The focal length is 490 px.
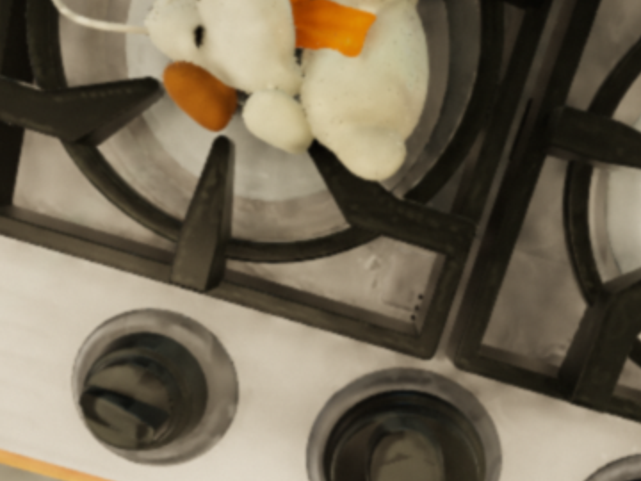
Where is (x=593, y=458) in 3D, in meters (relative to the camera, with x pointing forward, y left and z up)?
(0.140, -0.085, -0.068)

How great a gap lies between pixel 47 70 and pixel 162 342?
77 mm

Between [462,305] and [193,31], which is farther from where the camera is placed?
[462,305]

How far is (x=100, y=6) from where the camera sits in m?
0.147

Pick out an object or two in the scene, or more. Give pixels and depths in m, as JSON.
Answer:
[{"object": "stove knob", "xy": [397, 460], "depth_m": 0.128}]

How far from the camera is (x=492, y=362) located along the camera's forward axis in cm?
13.1

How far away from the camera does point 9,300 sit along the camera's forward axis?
0.525 feet

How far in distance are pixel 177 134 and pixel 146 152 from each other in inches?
0.51

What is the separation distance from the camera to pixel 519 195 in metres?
0.126

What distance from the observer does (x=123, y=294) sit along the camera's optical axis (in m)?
0.155

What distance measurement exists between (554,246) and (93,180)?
128 millimetres

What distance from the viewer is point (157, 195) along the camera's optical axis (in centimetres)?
15.0

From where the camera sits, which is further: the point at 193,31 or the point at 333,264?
the point at 333,264

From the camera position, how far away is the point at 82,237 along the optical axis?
0.470ft

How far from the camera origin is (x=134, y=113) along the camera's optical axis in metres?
0.131

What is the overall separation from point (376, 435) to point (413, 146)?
8.1cm

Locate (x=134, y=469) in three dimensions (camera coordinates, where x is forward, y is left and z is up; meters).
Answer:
(0.161, 0.059, -0.074)
